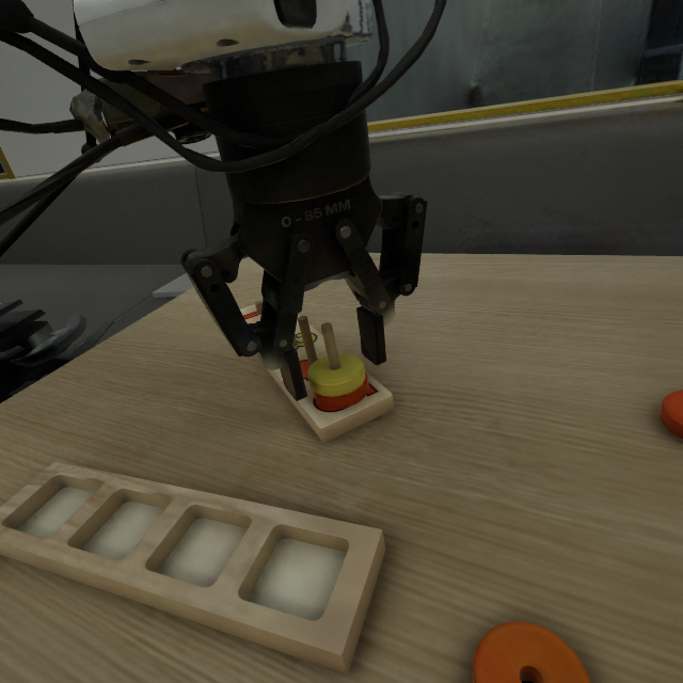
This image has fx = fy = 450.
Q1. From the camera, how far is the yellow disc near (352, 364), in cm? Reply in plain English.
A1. The camera sees the yellow disc near (352, 364) at a depth of 28.7 centimeters.

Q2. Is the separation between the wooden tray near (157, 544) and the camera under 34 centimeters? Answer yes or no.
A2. Yes

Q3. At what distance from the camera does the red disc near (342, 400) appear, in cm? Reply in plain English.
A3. From the viewpoint of this photo, the red disc near (342, 400) is 27.9 centimeters away.

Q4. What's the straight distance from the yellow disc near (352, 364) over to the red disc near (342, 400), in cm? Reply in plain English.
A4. The distance from the yellow disc near (352, 364) to the red disc near (342, 400) is 2.5 centimeters.

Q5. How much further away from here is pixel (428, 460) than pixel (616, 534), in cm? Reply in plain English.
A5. The distance from the camera to pixel (428, 460) minus the distance to pixel (616, 534) comes out to 5.4 centimeters.

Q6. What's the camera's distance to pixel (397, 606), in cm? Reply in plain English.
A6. Pixel (397, 606) has a depth from the camera of 18.5 centimeters.

